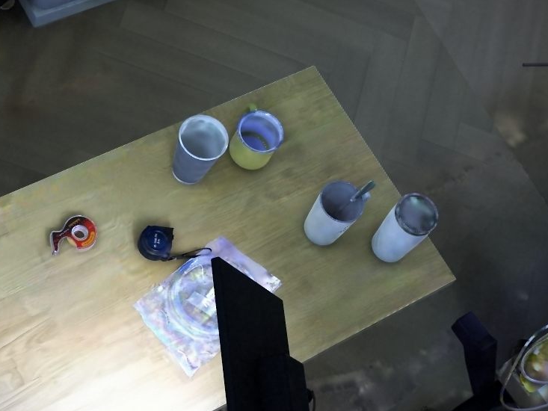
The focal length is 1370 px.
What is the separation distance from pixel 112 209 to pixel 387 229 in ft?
1.648

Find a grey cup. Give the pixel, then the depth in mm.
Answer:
(194, 161), 2444 mm

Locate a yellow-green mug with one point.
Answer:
[269,132]

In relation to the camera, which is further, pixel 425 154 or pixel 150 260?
pixel 425 154

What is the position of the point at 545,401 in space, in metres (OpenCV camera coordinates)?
(0.547, 0.395, 2.756)

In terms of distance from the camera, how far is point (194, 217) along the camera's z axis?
2.531 meters

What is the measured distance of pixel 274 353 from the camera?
6.802 feet

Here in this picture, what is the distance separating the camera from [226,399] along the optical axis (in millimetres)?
1885

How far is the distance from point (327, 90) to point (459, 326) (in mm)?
550

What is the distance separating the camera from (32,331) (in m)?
2.359

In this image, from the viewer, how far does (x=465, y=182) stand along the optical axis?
3.544 meters

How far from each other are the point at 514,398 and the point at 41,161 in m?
1.231

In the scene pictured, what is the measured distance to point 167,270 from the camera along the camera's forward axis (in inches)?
97.35

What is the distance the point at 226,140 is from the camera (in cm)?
245.8

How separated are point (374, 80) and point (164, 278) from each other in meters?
1.307

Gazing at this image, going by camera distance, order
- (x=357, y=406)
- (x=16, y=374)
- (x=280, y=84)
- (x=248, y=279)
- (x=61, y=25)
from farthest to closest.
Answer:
(x=61, y=25) > (x=357, y=406) > (x=280, y=84) > (x=16, y=374) > (x=248, y=279)

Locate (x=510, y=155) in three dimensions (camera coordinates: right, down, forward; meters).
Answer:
(0.627, -0.133, 3.620)

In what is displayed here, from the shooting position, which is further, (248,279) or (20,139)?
(20,139)

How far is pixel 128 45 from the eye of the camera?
344.2 cm
